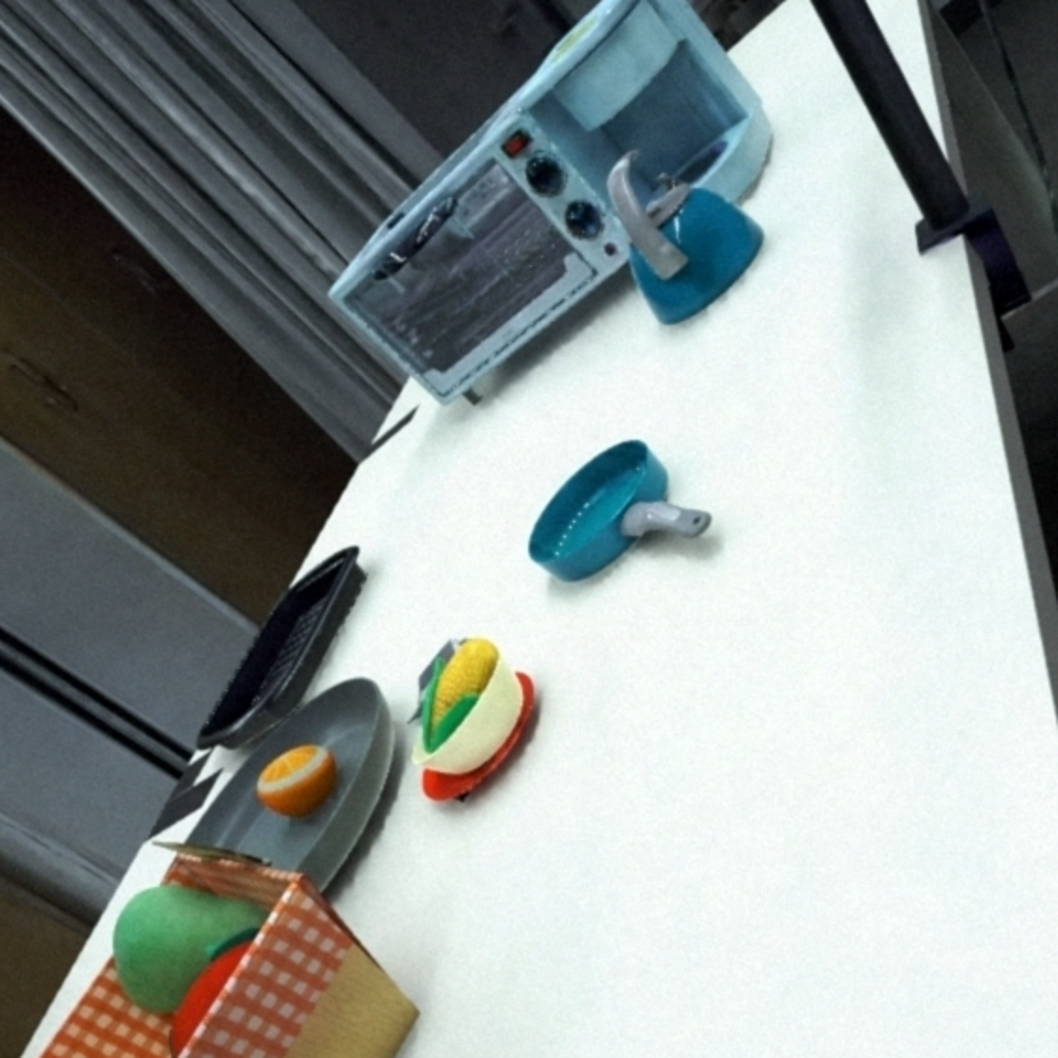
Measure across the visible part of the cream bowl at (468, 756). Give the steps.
True size ≈ 7.0 cm
Opposite edges: (432, 768), (518, 682)
Size in pixels = √((518 - 432)² + (768 - 682)²) = 122 px
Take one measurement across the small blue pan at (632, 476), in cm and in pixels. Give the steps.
True size ≈ 10.4 cm
Opposite edges: (555, 578), (668, 475)
Size in pixels = √((668 - 555)² + (578 - 475)²) = 153 px
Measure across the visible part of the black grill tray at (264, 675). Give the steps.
True size ≈ 23.8 cm
Opposite edges: (230, 749), (349, 547)
Size in pixels = √((349 - 230)² + (749 - 547)²) = 234 px
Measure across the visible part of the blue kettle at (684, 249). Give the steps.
True size ≈ 13.4 cm
Opposite edges: (610, 175), (726, 291)
Size in pixels = √((726 - 610)² + (291 - 175)²) = 164 px
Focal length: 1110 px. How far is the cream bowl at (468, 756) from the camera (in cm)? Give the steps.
Distance = focal length · true size / size in pixels = 1110 · 7.0 / 122 = 63.7 cm
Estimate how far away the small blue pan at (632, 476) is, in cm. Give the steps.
Distance = focal length · true size / size in pixels = 1110 · 10.4 / 153 = 75.5 cm
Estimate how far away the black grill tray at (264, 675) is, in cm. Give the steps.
Distance = focal length · true size / size in pixels = 1110 · 23.8 / 234 = 112.9 cm
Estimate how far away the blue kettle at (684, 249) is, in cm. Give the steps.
Distance = focal length · true size / size in pixels = 1110 · 13.4 / 164 = 90.7 cm
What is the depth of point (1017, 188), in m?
1.643
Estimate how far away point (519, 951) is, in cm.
52.6
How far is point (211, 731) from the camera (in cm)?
107.8
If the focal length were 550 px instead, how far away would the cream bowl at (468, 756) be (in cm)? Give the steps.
Distance = focal length · true size / size in pixels = 550 · 7.0 / 122 = 31.6 cm
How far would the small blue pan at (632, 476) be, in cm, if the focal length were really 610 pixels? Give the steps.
Distance = focal length · true size / size in pixels = 610 · 10.4 / 153 = 41.5 cm
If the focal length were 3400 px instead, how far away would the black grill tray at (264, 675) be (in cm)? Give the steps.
Distance = focal length · true size / size in pixels = 3400 · 23.8 / 234 = 345.8 cm
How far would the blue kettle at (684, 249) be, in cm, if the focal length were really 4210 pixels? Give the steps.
Distance = focal length · true size / size in pixels = 4210 · 13.4 / 164 = 344.0 cm
